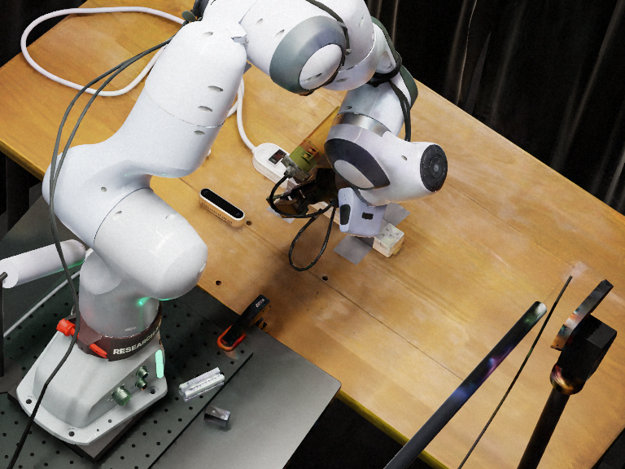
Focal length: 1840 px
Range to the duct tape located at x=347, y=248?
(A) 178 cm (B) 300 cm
B
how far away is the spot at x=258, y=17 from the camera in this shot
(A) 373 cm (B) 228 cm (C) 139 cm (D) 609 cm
B
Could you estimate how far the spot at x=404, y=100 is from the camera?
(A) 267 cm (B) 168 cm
A
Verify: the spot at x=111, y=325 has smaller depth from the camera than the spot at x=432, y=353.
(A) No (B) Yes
B
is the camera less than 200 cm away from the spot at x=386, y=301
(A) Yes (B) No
B
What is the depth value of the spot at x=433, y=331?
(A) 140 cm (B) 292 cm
B
